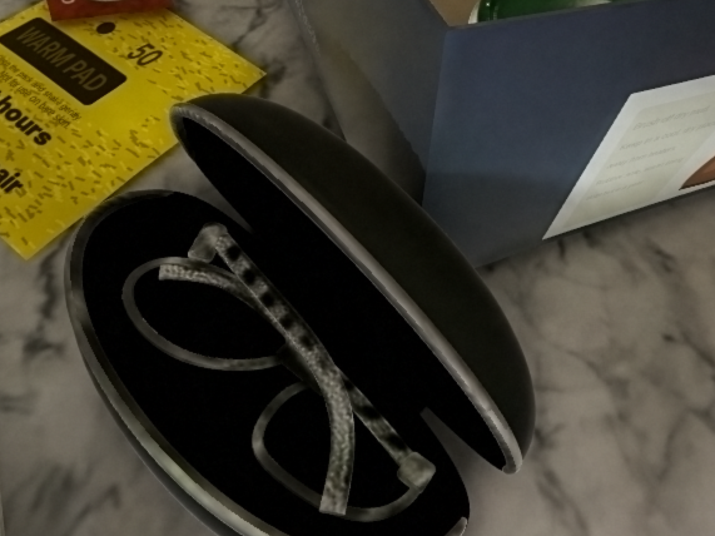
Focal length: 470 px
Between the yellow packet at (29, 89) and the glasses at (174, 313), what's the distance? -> about 0.163 meters
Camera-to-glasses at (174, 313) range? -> about 0.170 meters
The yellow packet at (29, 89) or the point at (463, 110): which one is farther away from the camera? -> the yellow packet at (29, 89)
